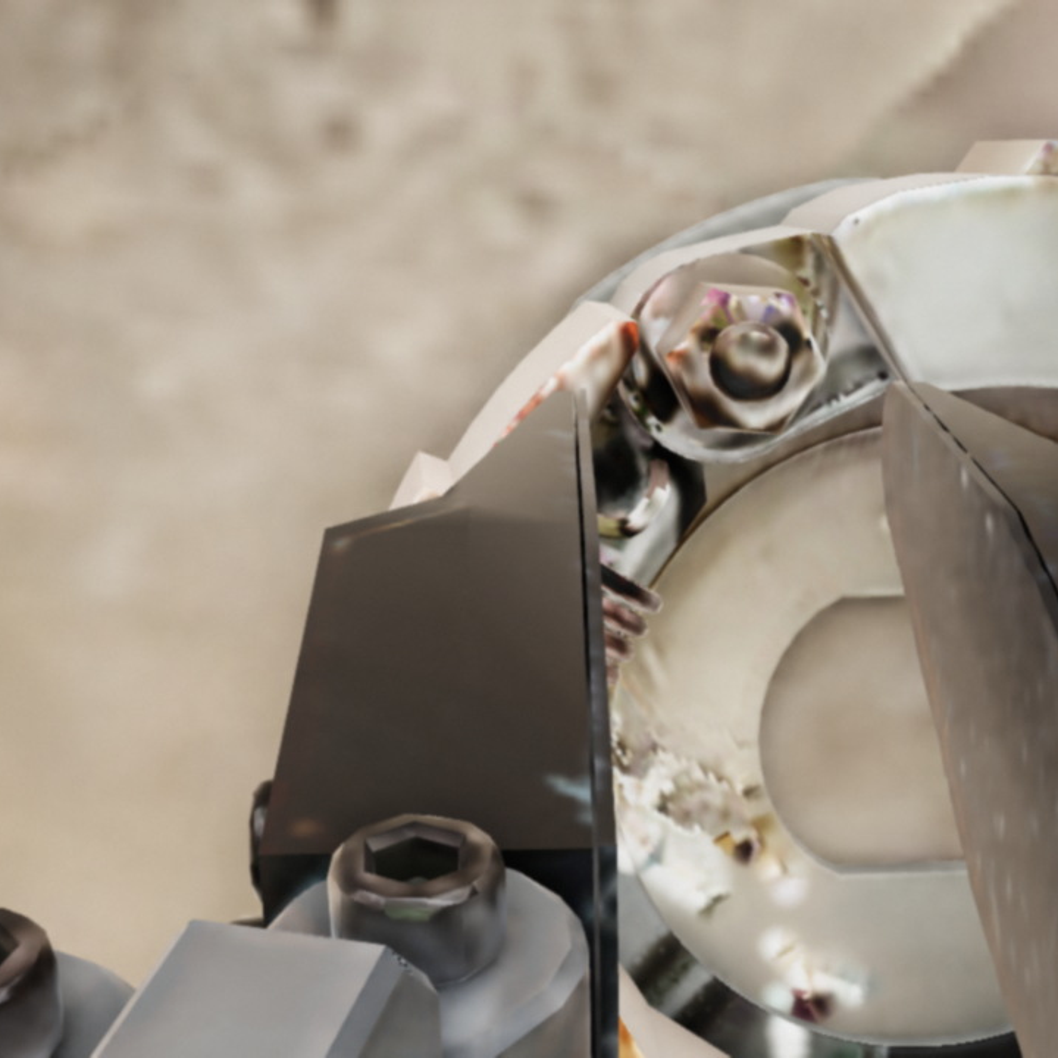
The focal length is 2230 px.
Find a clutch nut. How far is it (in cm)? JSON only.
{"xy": [709, 368], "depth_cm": 15.6}
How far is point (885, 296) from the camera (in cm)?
15.8
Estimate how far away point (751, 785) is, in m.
0.189
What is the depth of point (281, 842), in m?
0.075
